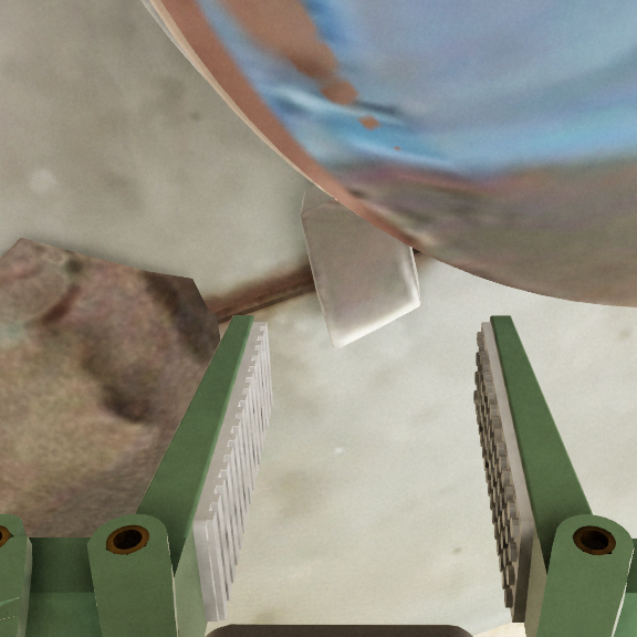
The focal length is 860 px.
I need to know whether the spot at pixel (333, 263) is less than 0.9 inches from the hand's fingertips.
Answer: No.
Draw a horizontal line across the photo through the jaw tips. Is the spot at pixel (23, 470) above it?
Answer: No.
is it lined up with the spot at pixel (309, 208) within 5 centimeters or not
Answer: Yes.
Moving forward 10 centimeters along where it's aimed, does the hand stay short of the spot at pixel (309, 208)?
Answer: No.
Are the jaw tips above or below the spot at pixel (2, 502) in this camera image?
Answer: Above.
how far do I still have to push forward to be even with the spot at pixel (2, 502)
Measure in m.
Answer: 0.038 meters.
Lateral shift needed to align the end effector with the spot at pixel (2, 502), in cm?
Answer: Left 11.6 centimeters.
